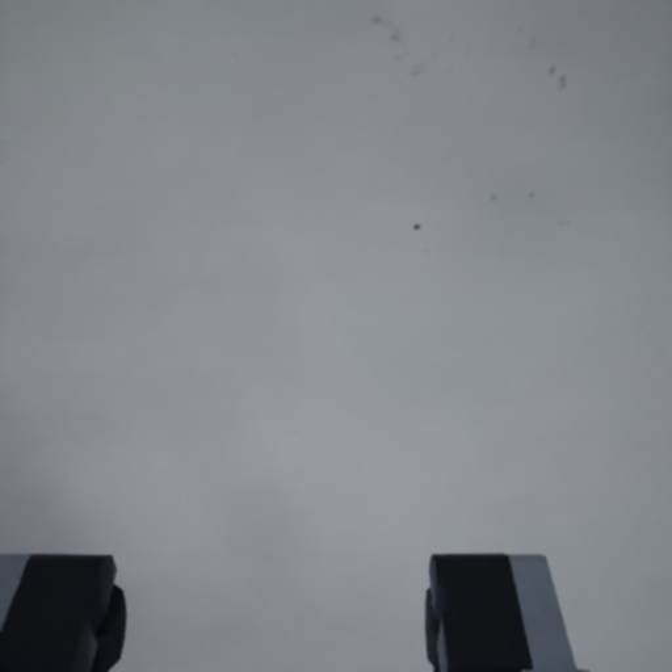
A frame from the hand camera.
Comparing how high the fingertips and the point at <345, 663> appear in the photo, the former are higher.
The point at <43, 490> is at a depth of 22.0 centimetres.
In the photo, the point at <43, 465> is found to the left of the gripper.
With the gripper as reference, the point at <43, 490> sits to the left.
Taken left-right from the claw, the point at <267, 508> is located 1.1 centimetres to the left.
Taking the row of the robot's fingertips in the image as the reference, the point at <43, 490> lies above it.
